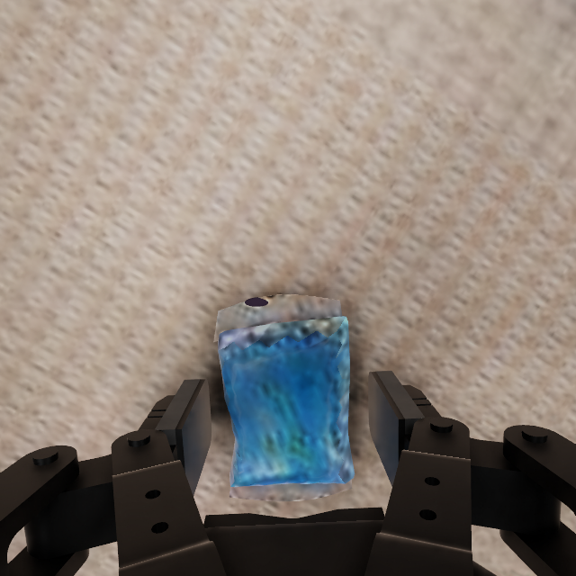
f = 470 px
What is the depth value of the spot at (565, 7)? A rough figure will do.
14 centimetres, roughly.
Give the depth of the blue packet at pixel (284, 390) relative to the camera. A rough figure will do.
Looks like 14 centimetres.
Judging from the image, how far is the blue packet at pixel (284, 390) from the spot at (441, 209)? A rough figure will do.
Just about 7 centimetres.
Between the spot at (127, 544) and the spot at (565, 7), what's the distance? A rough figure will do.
Straight line: 17 centimetres.
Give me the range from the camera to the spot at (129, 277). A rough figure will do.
Around 15 centimetres.
